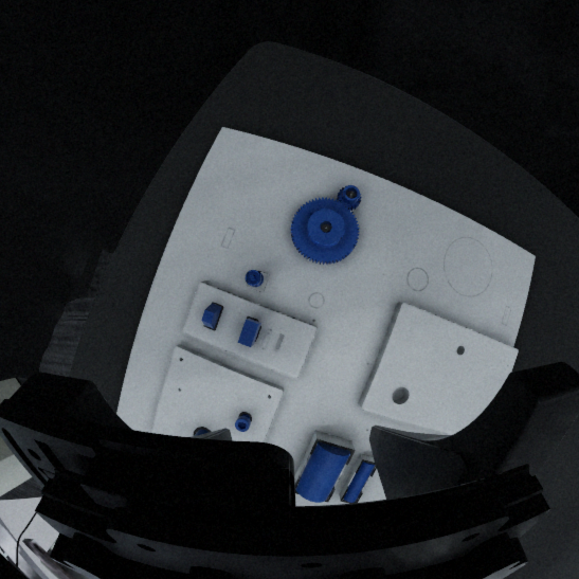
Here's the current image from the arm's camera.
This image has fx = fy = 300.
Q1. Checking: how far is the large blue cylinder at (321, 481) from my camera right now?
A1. 235 millimeters

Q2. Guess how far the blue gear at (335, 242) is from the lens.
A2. 258 millimeters

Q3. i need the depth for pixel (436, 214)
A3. 276 millimeters

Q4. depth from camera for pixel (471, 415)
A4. 251 millimeters

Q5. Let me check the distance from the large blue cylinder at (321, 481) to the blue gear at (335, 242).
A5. 215 millimeters

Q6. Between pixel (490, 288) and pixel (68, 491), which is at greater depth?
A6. pixel (490, 288)

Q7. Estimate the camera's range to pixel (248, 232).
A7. 282 millimeters

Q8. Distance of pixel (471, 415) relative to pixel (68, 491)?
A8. 325 millimeters

